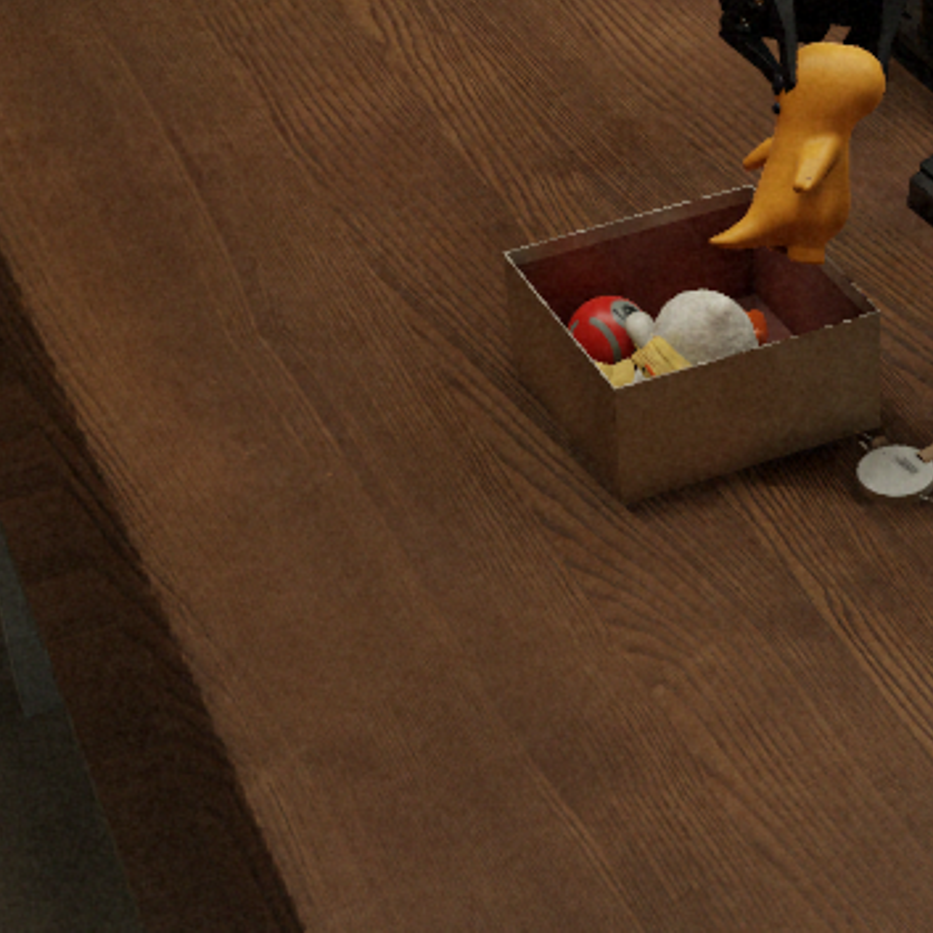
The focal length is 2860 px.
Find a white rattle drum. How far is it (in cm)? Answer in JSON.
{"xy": [915, 479], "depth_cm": 183.0}
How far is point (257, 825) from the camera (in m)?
1.627
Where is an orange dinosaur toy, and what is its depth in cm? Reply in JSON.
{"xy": [841, 83], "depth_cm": 175.5}
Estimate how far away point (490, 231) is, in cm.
216.1
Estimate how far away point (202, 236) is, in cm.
219.3
